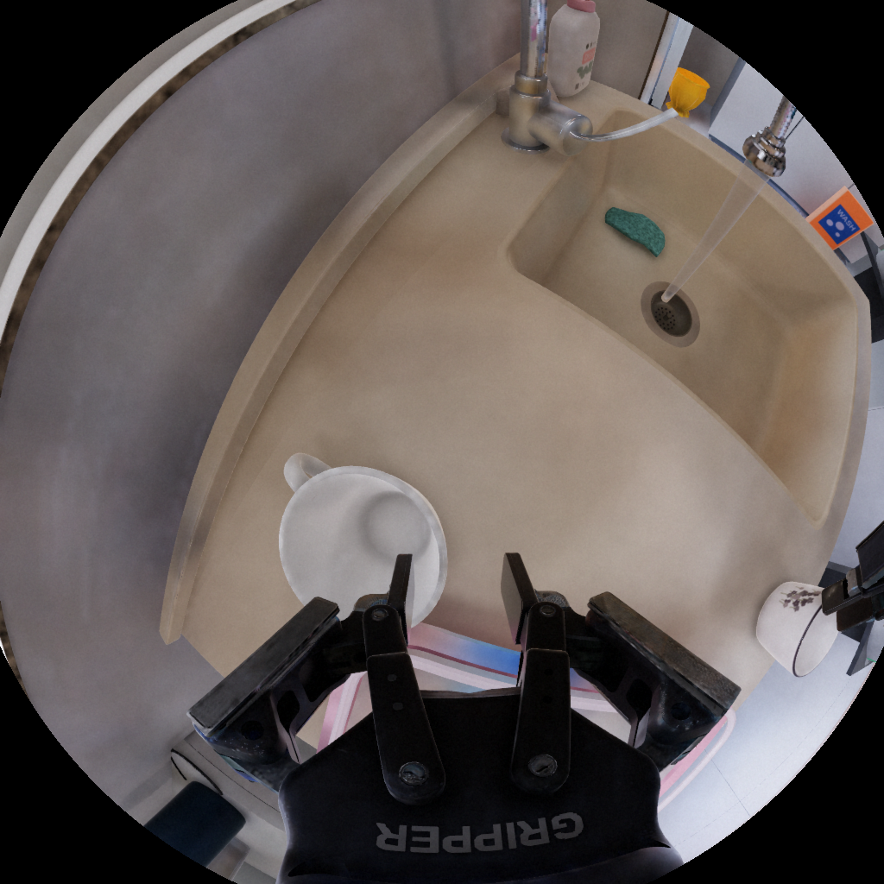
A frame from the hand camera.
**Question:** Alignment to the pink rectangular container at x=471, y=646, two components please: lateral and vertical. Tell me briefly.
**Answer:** That's 0.5 in right and 3.2 in down.

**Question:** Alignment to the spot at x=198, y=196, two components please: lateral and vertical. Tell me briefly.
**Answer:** That's 5.9 in left and 7.9 in up.

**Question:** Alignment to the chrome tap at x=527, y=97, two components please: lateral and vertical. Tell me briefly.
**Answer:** That's 2.6 in right and 13.4 in up.

